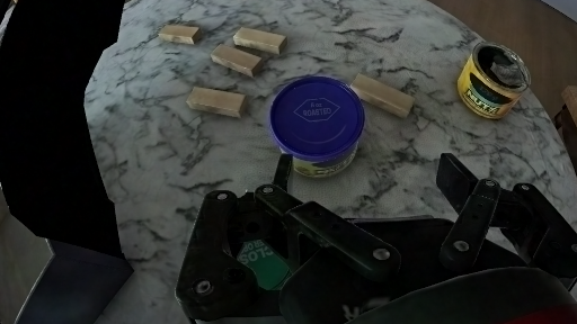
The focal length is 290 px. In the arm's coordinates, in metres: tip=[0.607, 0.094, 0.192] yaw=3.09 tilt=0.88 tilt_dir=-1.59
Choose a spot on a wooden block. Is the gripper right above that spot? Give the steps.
Wooden block: pixel (246, 65)
Spot straight below the gripper: (350, 208)
Error right in the image ≈ -0.123 m
Error up in the image ≈ 0.180 m
Image right, in the arm's axes = (cos(yaw), sin(yaw)) = (cos(3.09), sin(3.09)) = (-0.999, 0.052)
Image up, in the arm's axes = (-sin(yaw), cos(yaw)) = (-0.052, -0.999)
Move = error right × image right + error up × image up = -0.123 × (-0.999, 0.052) + 0.180 × (-0.052, -0.999) = (0.114, -0.186) m
New position = tip + move = (0.607, 0.094) + (0.114, -0.186) = (0.721, -0.092) m
Distance to move = √(0.114² + (-0.186)²) = 0.218 m
Lined up (within 0.02 m)? 0.218 ≥ 0.02, so no
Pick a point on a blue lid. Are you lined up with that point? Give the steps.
Blue lid: pixel (321, 106)
Spot straight below the gripper: (350, 208)
Error right in the image ≈ -0.027 m
Error up in the image ≈ 0.078 m
Image right, in the arm's axes = (cos(yaw), sin(yaw)) = (cos(3.09), sin(3.09)) = (-0.999, 0.052)
Image up, in the arm's axes = (-sin(yaw), cos(yaw)) = (-0.052, -0.999)
Move = error right × image right + error up × image up = -0.027 × (-0.999, 0.052) + 0.078 × (-0.052, -0.999) = (0.023, -0.079) m
New position = tip + move = (0.607, 0.094) + (0.023, -0.079) = (0.630, 0.015) m
Distance to move = √(0.023² + (-0.079)²) = 0.082 m
Lined up (within 0.02 m)? 0.082 ≥ 0.02, so no
